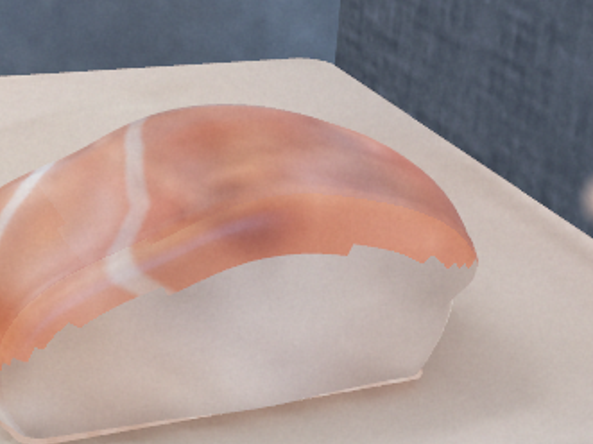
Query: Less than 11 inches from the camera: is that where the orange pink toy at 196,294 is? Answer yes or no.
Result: yes
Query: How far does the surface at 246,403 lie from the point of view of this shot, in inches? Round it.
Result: about 6 inches
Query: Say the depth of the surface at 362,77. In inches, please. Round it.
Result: about 17 inches
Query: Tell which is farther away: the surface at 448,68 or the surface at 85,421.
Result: the surface at 448,68
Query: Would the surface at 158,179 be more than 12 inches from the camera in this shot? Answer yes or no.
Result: no
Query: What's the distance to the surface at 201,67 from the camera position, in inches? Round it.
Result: about 11 inches
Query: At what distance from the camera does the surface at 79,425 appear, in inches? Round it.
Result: about 6 inches
